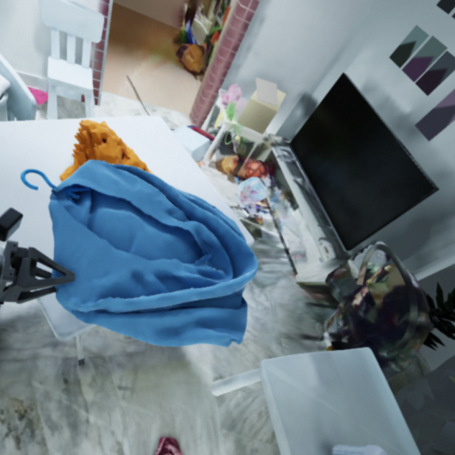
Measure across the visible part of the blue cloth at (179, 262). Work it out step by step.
Real size ≈ 43.2 cm
Opposite edges: (54, 237), (254, 277)
Size in pixels = √((254 - 54)² + (277 - 237)²) = 204 px
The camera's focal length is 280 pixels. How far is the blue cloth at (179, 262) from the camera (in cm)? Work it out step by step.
Depth = focal length × real size / size in pixels = 280 × 43.2 / 204 = 59.3 cm
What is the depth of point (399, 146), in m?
1.65
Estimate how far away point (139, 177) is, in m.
0.67
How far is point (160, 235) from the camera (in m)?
0.66
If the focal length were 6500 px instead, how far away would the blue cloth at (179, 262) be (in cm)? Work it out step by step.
Depth = focal length × real size / size in pixels = 6500 × 43.2 / 204 = 1376.5 cm
